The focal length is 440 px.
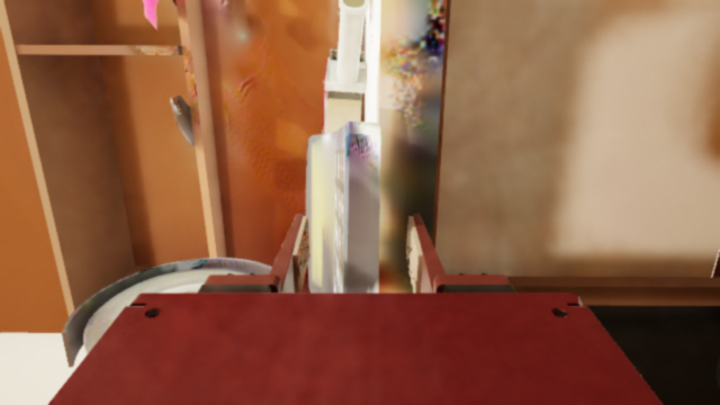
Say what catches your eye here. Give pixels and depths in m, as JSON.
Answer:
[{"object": "pink cloth", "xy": [147, 6], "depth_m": 0.783}]

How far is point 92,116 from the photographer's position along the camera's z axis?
1.132 metres

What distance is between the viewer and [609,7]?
3.138 ft

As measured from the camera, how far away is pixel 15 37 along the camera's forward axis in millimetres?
877

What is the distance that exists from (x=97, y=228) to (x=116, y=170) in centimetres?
18.3

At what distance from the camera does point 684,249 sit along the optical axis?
1136 millimetres

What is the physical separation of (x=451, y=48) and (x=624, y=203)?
0.583 metres

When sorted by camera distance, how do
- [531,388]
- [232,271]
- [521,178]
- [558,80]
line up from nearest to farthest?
1. [531,388]
2. [232,271]
3. [558,80]
4. [521,178]

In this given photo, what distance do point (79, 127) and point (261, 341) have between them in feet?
3.891

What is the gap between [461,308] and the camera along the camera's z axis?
0.133m

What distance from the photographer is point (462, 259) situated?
1.146 meters

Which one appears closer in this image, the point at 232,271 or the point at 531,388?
the point at 531,388

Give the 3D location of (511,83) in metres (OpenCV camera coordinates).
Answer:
(0.347, -0.272, 1.007)

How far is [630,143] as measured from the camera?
1.050 m

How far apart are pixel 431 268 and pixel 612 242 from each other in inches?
45.11

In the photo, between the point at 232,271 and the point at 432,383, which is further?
the point at 232,271

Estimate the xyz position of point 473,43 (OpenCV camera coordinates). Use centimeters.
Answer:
(25.2, -35.5, 98.0)

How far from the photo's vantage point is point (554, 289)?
3.393 ft
